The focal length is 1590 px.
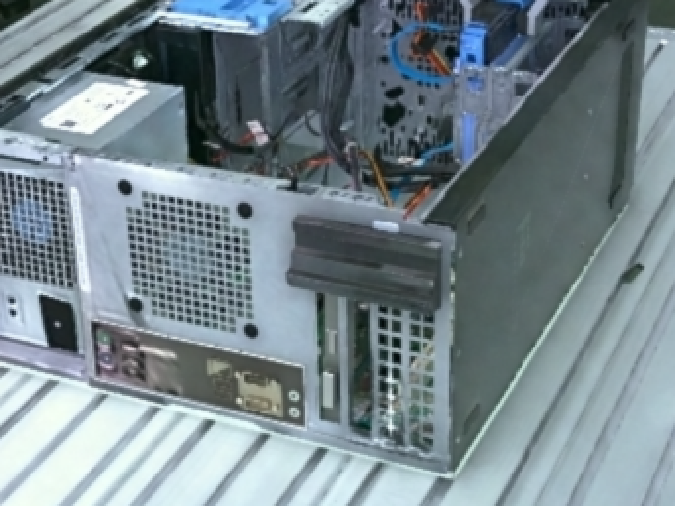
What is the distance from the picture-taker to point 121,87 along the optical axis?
1111 millimetres

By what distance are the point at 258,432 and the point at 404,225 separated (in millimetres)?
195

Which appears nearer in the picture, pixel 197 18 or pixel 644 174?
pixel 197 18

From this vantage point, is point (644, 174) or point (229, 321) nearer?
point (229, 321)

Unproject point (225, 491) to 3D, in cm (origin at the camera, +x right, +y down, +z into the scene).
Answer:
(-6.9, 14.7, 98.4)

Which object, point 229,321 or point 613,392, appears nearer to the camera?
point 229,321

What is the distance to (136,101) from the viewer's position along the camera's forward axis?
1.09 metres

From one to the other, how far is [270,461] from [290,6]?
40.4 centimetres

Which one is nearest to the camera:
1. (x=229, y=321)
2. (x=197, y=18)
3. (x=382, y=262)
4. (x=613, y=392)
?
(x=382, y=262)

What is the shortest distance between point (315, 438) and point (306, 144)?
0.33m

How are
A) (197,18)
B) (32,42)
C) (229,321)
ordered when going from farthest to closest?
(32,42) → (197,18) → (229,321)

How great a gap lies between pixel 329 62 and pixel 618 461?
426 millimetres

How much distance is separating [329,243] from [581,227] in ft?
0.99

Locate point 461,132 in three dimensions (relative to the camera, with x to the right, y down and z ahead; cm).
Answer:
(9.0, -8.8, 116.8)

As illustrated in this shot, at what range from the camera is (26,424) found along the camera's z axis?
1.03m

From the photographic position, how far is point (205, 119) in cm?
124.2

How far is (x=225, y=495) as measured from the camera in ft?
3.15

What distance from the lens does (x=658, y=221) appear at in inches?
49.74

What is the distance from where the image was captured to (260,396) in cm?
100.3

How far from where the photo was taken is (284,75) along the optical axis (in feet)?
4.09

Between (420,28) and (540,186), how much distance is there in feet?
0.81

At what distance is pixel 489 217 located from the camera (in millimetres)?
942

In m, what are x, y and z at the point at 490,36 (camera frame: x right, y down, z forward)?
(0.109, -0.154, 1.135)
